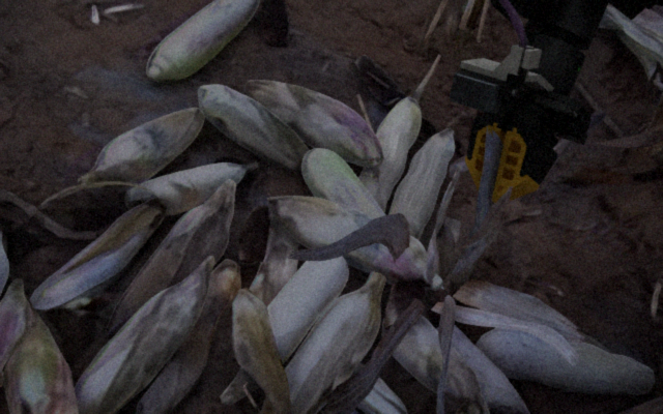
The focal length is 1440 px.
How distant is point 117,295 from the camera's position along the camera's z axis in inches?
62.95

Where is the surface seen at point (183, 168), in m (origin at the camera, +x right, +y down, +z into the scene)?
(-0.181, -0.048, 1.767)

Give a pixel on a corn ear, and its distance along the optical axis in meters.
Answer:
(118, 240), 1.630 meters

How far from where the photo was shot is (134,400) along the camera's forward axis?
1510mm

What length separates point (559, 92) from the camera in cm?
119.7

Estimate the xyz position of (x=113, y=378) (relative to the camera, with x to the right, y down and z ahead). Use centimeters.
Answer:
(-22.2, 17.5, 147.3)

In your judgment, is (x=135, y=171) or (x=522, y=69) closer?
(x=522, y=69)

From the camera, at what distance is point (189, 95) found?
1877 mm

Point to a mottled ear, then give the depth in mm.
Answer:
(110,379), 1473 mm

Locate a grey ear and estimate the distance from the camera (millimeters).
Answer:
(249, 122), 1780 millimeters

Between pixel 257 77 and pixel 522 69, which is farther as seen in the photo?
pixel 257 77

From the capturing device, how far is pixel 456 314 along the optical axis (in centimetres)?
117.8

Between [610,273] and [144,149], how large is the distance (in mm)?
570

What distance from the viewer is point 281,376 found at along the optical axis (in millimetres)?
1469

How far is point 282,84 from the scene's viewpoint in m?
1.842

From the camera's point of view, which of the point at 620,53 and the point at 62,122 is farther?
the point at 620,53

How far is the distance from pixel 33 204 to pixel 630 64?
0.819 meters

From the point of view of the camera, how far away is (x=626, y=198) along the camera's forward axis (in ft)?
5.965

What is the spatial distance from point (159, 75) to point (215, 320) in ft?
1.451

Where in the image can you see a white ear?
(439, 149)

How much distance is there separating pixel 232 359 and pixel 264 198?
268 millimetres
